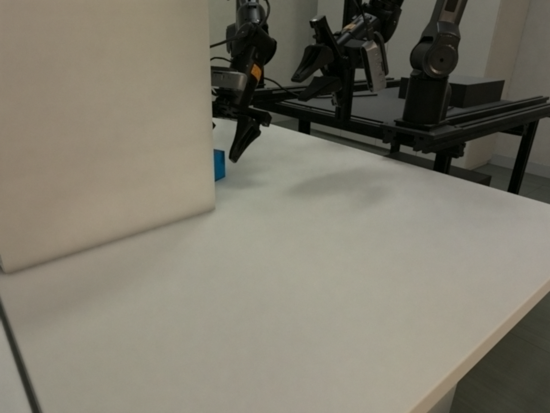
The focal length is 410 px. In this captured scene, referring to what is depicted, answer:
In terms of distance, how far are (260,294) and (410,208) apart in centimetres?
31.2

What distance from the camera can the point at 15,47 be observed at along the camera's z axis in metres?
0.37

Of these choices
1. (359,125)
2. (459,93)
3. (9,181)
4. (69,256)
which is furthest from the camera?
(459,93)

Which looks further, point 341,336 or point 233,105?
point 233,105

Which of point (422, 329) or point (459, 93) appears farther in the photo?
point (459, 93)

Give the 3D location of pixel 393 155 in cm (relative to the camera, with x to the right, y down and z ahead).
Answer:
(47.9, -20.4, 165.2)

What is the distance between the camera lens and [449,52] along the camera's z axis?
0.73 metres

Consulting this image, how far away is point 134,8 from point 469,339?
0.46 meters

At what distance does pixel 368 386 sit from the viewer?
1.002 ft

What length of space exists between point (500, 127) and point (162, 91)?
2.722ft

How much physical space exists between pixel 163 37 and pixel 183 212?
220mm

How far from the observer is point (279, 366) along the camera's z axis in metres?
0.32

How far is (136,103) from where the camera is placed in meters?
0.47

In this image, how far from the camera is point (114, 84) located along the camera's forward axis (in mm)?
442

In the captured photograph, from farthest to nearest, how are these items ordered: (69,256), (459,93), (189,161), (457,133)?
(459,93), (457,133), (189,161), (69,256)

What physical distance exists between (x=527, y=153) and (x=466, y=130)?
27.70 inches

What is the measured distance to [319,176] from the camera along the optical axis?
2.416 feet

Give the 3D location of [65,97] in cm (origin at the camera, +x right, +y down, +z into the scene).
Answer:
(-21.2, -11.1, 41.4)

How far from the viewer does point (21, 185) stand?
412 mm

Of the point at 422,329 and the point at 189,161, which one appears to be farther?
the point at 189,161

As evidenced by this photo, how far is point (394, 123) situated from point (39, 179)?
66.6cm

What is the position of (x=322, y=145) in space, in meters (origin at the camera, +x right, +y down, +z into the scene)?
(0.109, -0.139, 0.932)

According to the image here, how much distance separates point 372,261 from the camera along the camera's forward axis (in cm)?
47.0
